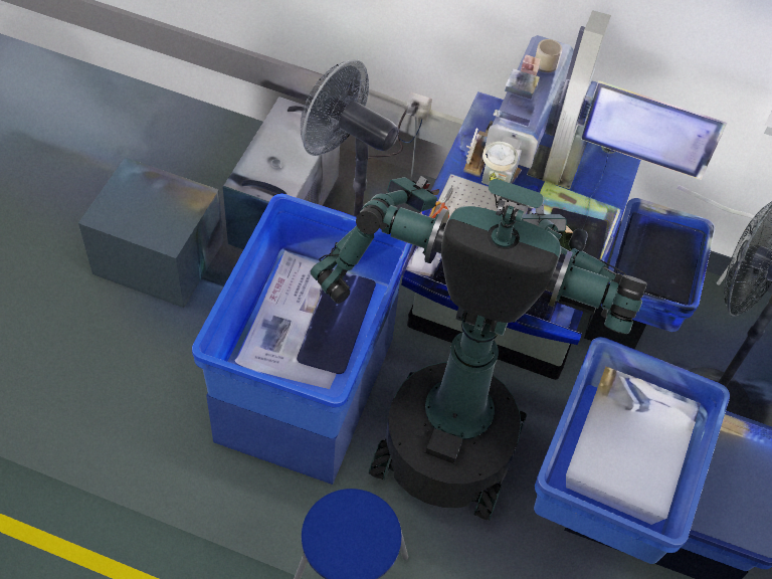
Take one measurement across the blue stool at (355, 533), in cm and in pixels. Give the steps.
Physical size ≈ 31.9 cm
Opposite edges: (301, 533), (401, 533)
Size in the image = 401 - 301 = 100 px
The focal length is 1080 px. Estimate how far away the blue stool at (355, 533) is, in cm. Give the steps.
Distance = focal length * physical size / size in the image = 1080 * 31.9 / 100 = 344.5 cm
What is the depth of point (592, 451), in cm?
354.2
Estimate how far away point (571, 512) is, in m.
3.419
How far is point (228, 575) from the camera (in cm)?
378.6
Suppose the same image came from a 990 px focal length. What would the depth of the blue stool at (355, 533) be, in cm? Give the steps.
Distance = focal length * physical size / size in the image = 990 * 31.9 / 100 = 315.8 cm
